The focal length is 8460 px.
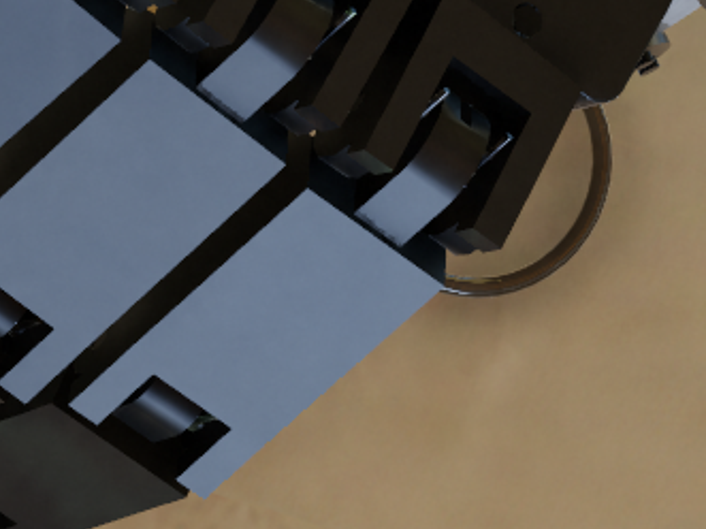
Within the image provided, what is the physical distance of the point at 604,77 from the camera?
132.0 centimetres

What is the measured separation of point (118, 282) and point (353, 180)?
40 millimetres

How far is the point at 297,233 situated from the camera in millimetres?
1310

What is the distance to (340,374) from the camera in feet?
4.352

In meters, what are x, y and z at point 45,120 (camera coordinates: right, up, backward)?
(-0.048, 0.022, -1.312)

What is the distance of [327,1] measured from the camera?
4.263 ft

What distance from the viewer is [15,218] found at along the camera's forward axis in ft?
4.295

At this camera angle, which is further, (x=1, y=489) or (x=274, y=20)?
(x=1, y=489)

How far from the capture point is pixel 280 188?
1314 mm

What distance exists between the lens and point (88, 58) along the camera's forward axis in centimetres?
129.3

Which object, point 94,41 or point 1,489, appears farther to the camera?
point 1,489

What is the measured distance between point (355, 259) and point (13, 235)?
0.174 ft

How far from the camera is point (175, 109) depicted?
1297 mm

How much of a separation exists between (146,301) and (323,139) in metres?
0.043

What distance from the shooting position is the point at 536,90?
1.312 m

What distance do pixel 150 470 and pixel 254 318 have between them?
0.039 meters

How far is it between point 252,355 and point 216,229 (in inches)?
0.81

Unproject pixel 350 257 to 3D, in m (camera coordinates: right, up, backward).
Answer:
(0.000, 0.001, -1.312)

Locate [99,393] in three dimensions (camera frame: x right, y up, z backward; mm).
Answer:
(-40, -20, -1331)
